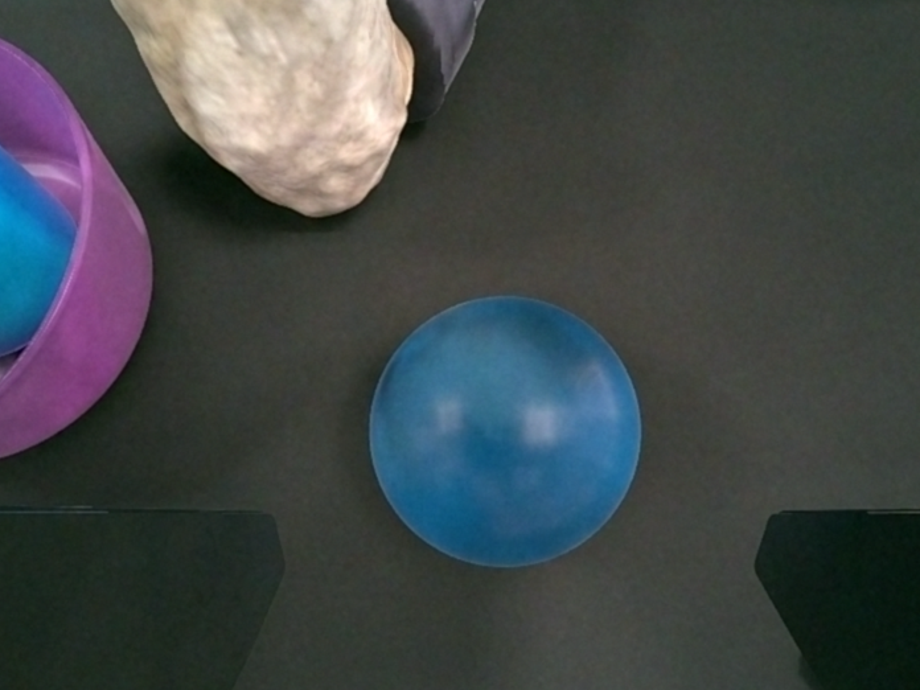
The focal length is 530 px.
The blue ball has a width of 6 centimetres.
